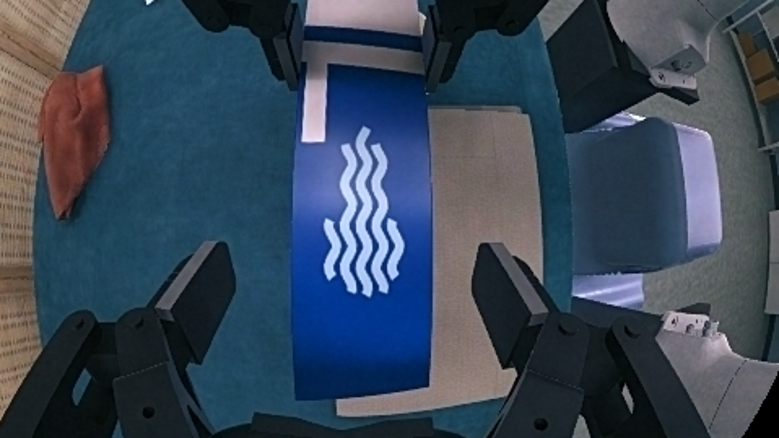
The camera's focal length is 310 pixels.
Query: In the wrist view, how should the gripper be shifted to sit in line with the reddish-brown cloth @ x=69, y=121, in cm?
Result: 33.6 to the left / 4.2 up
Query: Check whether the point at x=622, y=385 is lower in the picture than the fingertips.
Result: yes
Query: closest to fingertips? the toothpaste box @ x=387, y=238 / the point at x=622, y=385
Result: toothpaste box @ x=387, y=238
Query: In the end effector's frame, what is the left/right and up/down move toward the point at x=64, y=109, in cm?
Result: 35.3 to the left / 5.6 up
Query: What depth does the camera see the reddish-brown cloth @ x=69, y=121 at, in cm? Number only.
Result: 24.6
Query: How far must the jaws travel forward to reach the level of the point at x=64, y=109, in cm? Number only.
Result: 17.2
